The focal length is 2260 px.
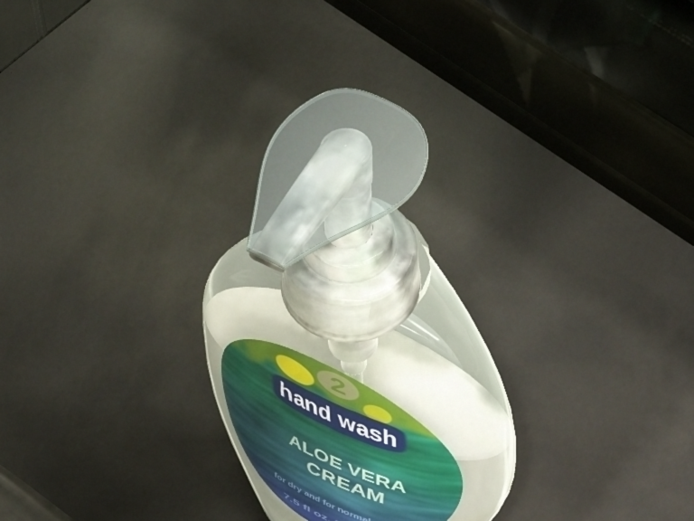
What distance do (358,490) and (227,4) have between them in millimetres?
212

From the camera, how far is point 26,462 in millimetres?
619

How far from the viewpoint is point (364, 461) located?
21.50 inches

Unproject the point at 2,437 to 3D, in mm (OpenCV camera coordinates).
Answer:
(-95, 49, 623)

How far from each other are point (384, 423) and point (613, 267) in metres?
0.146

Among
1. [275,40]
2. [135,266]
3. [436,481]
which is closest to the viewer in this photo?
[436,481]

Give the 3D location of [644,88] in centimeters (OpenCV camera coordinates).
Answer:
(8.2, -4.8, 62.5)

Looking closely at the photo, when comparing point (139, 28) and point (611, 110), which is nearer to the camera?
point (611, 110)

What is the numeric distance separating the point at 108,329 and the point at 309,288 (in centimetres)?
16.5

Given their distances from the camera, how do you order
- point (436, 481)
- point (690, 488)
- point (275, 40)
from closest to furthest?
point (436, 481) < point (690, 488) < point (275, 40)

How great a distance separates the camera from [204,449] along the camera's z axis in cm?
62.0

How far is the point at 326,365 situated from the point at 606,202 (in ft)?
0.567

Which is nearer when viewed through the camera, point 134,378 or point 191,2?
point 134,378

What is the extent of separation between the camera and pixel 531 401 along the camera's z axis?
0.627 metres

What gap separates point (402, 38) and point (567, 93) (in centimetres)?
6.7

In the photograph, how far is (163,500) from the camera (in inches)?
24.06

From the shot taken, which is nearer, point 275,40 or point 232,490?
point 232,490

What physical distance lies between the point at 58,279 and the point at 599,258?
157 millimetres

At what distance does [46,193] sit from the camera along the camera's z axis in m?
0.671

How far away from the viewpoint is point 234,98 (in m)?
0.691

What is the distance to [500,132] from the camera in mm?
682

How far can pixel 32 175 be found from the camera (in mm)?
675

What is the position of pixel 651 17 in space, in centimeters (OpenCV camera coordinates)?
(8.1, -6.5, 60.4)
